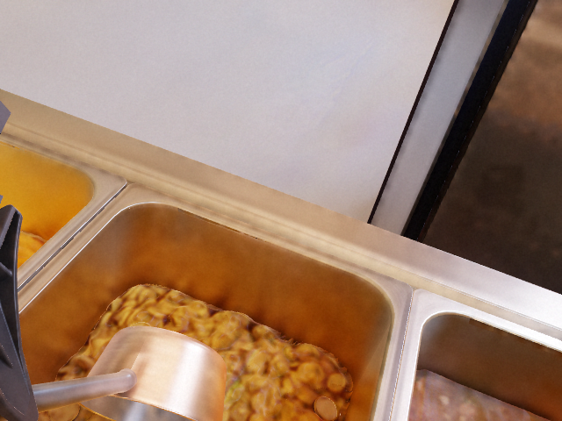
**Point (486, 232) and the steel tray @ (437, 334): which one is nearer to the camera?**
I'd say the steel tray @ (437, 334).

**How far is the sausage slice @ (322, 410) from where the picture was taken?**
59.8 cm or so.

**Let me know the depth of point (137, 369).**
That's 43.1 cm.

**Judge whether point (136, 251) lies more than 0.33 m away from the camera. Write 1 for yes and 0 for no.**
1

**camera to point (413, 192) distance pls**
106.3 cm, roughly.

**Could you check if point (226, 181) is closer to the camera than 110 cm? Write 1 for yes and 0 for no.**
1

